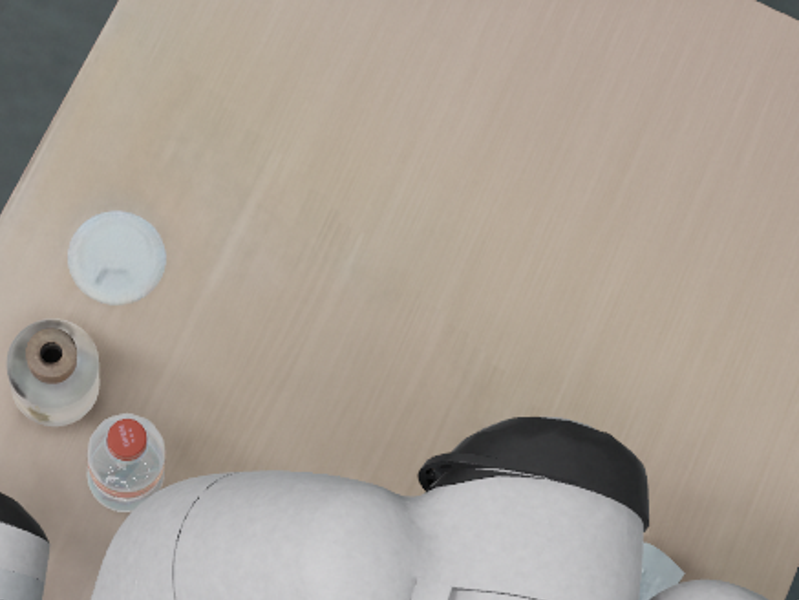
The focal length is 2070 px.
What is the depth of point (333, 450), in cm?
165.8
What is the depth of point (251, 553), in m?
1.034
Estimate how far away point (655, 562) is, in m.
1.626
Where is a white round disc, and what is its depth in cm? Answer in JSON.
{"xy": [95, 251], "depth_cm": 167.4}
